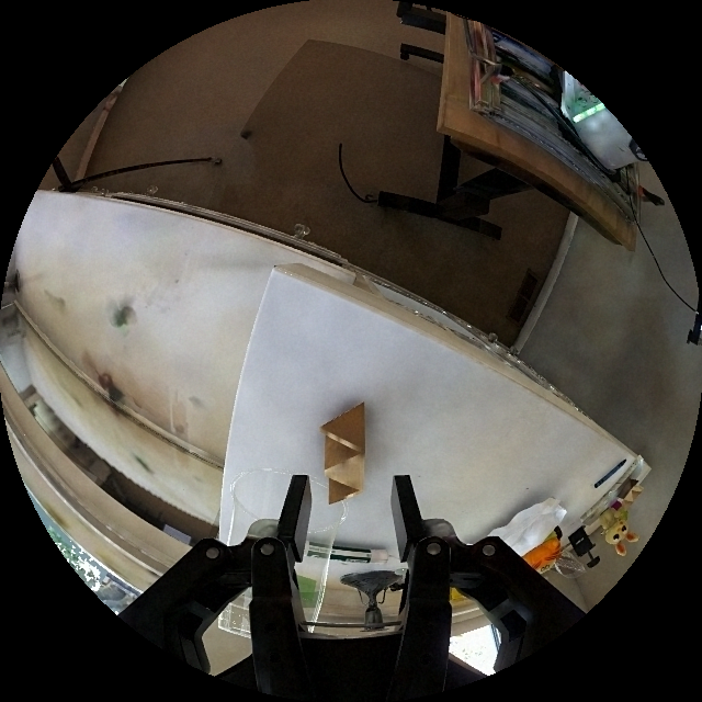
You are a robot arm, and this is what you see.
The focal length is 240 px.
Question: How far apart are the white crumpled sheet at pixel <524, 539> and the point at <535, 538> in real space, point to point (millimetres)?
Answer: About 17 mm.

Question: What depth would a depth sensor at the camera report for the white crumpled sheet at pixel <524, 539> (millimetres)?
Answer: About 203 mm.

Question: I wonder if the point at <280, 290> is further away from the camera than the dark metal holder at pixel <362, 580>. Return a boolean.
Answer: False

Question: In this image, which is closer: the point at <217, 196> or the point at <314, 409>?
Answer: The point at <314, 409>.

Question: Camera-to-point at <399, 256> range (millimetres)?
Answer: About 1089 mm.

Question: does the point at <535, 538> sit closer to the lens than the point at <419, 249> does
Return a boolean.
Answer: True

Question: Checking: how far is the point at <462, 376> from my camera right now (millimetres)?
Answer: About 119 mm.

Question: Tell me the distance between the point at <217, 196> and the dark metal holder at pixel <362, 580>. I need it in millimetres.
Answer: About 1496 mm.

